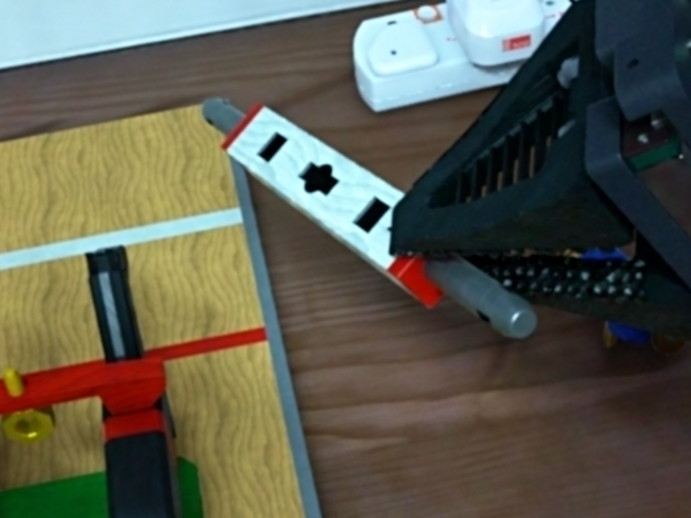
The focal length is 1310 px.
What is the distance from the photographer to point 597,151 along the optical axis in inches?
10.95

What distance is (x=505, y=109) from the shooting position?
332mm

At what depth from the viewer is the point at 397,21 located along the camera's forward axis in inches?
31.30

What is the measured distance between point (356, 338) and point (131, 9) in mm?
302

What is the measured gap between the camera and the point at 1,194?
739mm

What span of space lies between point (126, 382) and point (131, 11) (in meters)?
0.396

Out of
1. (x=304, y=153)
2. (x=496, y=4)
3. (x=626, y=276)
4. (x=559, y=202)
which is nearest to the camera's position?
(x=559, y=202)

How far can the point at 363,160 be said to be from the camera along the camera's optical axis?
0.744 meters

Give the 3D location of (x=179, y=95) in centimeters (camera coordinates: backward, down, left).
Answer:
(-80.2, -10.1, 10.3)

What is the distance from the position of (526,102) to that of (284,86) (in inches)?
18.97

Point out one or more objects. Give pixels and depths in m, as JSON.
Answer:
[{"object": "long rectangular beam", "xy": [264, 138], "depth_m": 0.431}, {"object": "power strip", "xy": [385, 57], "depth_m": 0.758}, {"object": "usb charger block", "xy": [497, 11], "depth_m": 0.739}]

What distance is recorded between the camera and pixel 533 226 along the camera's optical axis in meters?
0.303

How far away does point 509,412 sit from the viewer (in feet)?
1.994

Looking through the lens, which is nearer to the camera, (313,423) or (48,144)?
(313,423)

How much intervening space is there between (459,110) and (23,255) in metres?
0.265

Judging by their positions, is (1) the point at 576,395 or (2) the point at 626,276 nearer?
(2) the point at 626,276

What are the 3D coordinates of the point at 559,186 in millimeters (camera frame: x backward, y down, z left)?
(-289, -16, -47)

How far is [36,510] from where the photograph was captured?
575 millimetres
